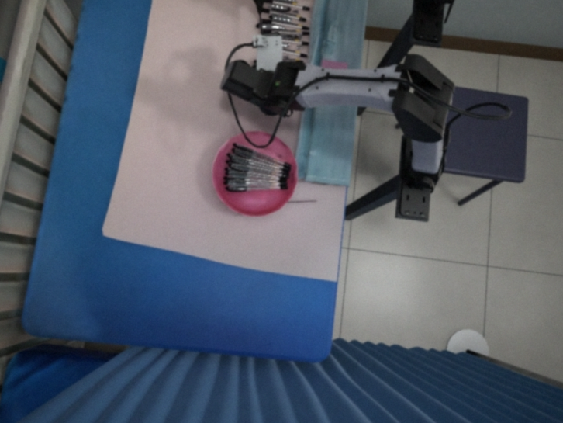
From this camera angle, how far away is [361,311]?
178.0cm

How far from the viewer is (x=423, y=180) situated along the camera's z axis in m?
0.95

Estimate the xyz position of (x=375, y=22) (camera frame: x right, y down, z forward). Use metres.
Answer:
(0.393, -0.785, 1.828)

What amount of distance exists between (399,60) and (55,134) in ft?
3.38

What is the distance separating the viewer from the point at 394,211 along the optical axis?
1.85 meters

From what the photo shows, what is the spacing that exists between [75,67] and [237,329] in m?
0.74

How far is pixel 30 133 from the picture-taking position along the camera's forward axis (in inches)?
37.90

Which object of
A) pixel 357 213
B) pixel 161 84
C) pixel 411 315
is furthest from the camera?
pixel 411 315

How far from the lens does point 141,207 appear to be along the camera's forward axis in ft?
3.37

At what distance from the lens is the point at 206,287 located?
3.339 feet

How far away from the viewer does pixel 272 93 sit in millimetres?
769

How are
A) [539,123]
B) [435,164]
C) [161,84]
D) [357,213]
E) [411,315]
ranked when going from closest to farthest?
[435,164]
[161,84]
[357,213]
[411,315]
[539,123]

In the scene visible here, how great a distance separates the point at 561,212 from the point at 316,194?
4.650ft

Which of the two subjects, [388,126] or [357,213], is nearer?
[357,213]

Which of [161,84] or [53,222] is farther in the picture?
[161,84]

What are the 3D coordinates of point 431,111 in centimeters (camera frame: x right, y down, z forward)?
(23.3, -15.5, 68.0)

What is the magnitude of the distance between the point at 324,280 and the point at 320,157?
0.29 meters

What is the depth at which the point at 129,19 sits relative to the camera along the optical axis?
42.88 inches

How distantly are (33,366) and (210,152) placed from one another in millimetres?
620

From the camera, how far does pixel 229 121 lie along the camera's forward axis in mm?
1075

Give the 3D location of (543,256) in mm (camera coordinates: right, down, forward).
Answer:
(1121, 193, 1879)

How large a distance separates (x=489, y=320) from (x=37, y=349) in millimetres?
1657

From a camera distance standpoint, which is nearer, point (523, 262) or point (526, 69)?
point (523, 262)
